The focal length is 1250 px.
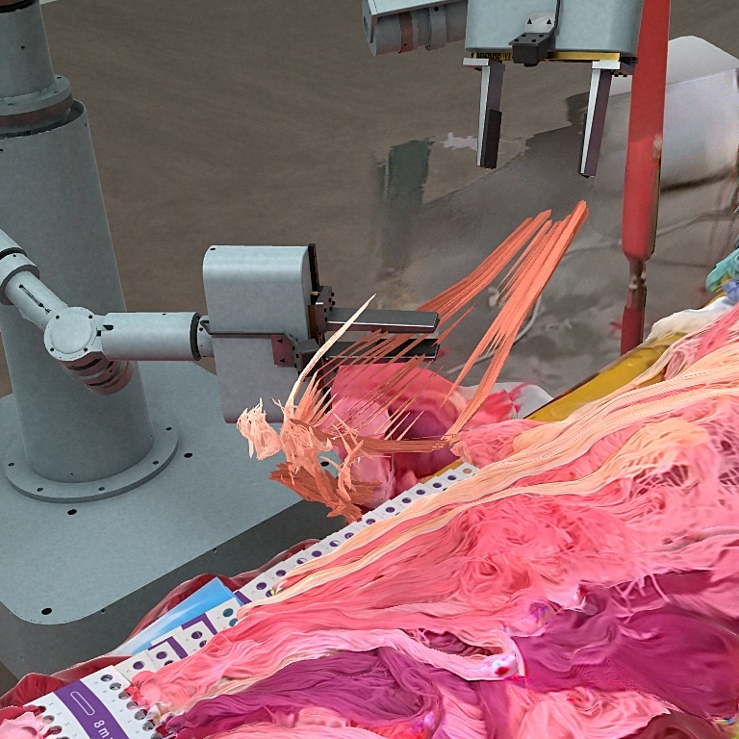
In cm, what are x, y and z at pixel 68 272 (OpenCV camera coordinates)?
(-38.1, -12.3, 158.5)

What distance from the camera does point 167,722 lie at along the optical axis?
945mm

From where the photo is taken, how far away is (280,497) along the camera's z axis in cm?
167.9

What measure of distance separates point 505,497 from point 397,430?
1.090 m

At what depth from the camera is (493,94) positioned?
44.52 inches

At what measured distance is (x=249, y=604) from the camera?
1.050 m

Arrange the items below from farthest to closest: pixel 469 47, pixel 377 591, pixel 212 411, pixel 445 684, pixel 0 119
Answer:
pixel 212 411 > pixel 0 119 > pixel 469 47 > pixel 377 591 > pixel 445 684

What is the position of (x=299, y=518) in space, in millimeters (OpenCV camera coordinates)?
(-94, 200, 1681)

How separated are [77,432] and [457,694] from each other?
34.55 inches

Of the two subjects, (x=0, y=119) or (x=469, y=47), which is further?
(x=0, y=119)

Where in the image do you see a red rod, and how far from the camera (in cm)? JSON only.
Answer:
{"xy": [641, 114], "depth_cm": 188.5}

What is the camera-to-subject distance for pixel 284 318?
1026 millimetres

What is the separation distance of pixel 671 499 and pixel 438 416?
1191 mm

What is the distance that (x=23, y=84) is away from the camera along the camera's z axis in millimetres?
1491

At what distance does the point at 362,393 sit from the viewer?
2.238 metres

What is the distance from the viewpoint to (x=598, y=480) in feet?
3.773

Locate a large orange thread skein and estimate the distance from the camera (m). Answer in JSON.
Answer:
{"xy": [510, 320], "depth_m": 1.055}

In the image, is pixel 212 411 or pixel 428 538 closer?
pixel 428 538

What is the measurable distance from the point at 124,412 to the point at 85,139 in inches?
14.98
